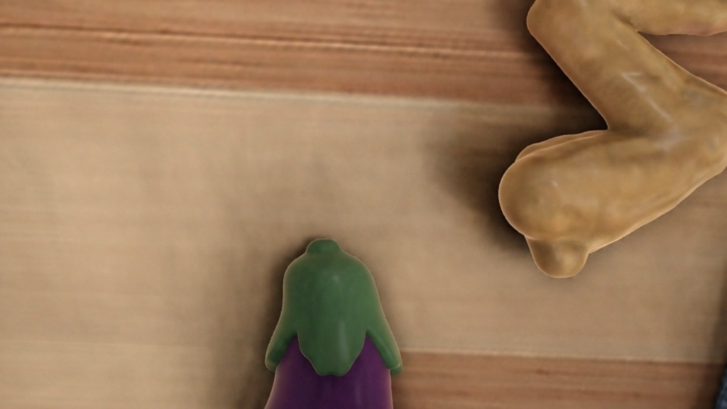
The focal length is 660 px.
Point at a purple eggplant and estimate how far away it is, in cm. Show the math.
Position in the image: (346, 336)
Endpoints: (277, 323), (388, 323)
Span in pixels = 388 - 277 = 111 px
Real span ≈ 2.5 cm
Distance = focal length · real span / span in pixels = 660 · 2.5 / 111 = 14.9 cm
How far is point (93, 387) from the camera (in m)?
0.153
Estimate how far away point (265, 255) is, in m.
0.155
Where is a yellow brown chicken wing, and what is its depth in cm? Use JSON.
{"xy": [556, 183], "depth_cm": 13.3}
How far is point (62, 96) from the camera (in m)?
0.154
